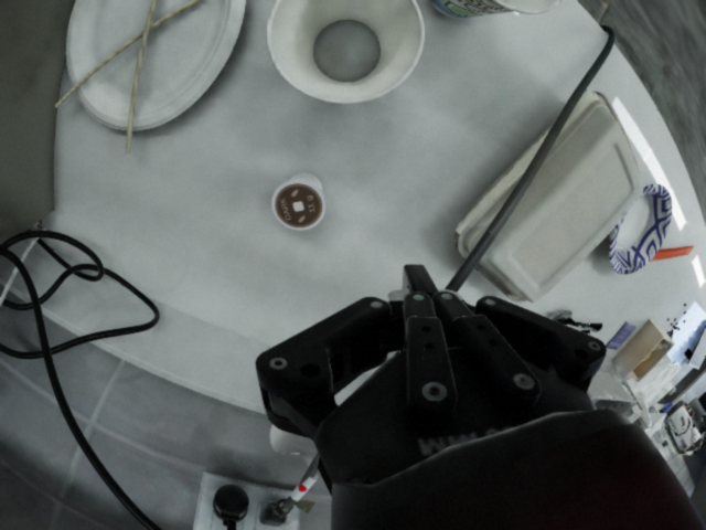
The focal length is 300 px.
Question: In this camera frame, is the coffee pod above or below where the gripper is pointing, i.e. should it move up or down? Tell me briefly.
Answer: I'd say up.

Question: gap between jaw tips and the point at x=237, y=251? Tell me briefly.
Answer: About 24.3 cm.

Question: how much to move the arm left or right and up or down so it lines up with the point at x=177, y=284
Tell me briefly.
Answer: Approximately 27.2 cm left and 9.2 cm down.

Question: If the hand keeps moving straight where it points, how far until the fingertips are level with the point at x=93, y=268? Tell me briefly.
Answer: Looks like 13.7 cm.

Question: What's the forward offset of the coffee pod from the fingertips along the tool axis? Tell me briefly.
Answer: 11.2 cm.

Question: Forward distance along the approach axis, fingertips to the point at x=177, y=284? Tell me briefly.
Answer: Approximately 18.0 cm.

Question: Where is the coffee pod left-right relative to the gripper fingers, and how far? Tell me briefly.
Answer: Probably 8.5 cm left.

Question: Camera view: the point at x=93, y=268 left or right of the gripper? Tell me briefly.
Answer: That's left.

